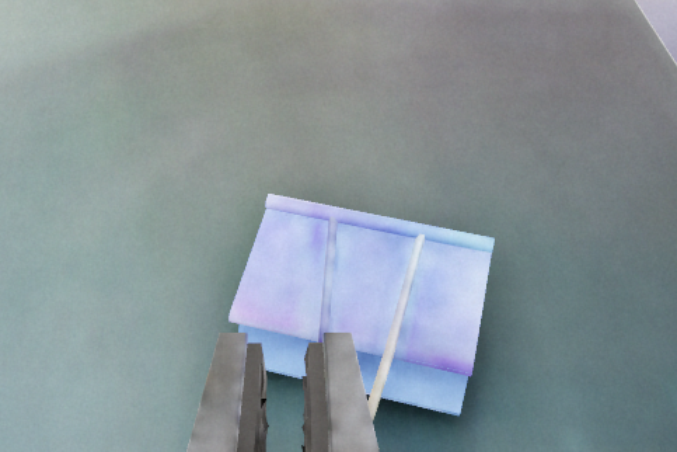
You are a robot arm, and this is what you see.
The spot at pixel x=231, y=226 — how far ahead of the fingertips along the approach axis? -> 7.0cm
Shift the hand to face the spot at pixel x=238, y=191: how much over and up or down? -> Left 1.2cm and up 0.3cm
Along the hand's up/down axis, how far is the spot at pixel x=290, y=294 from the gripper's pointing line? -> Up 0.3cm
How far does the TCP still need to travel forward to reach the level of the spot at pixel x=238, y=191? -> 8.0cm
Compared with the jaws, is the spot at pixel x=231, y=226 on the left or the right? -> Left
Forward distance along the gripper's pointing direction, fingertips to the spot at pixel x=290, y=294? -> 3.1cm
